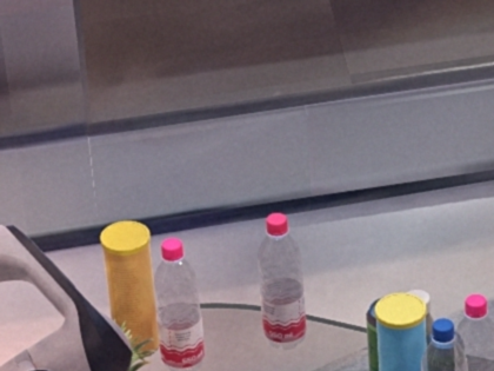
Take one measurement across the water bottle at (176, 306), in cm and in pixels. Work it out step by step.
True size ≈ 6.2 cm
Edge pixels: (156, 308), (199, 304)
Size in the image = √((199 - 156)² + (308 - 304)²) = 43 px
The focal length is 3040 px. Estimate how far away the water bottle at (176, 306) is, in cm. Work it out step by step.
Distance = focal length × true size / size in the image = 3040 × 6.2 / 43 = 438.3 cm
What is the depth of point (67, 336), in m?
3.818
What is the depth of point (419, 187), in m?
5.413
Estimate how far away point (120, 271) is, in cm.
433.8
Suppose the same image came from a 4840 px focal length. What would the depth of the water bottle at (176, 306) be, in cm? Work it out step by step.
Distance = focal length × true size / size in the image = 4840 × 6.2 / 43 = 697.9 cm
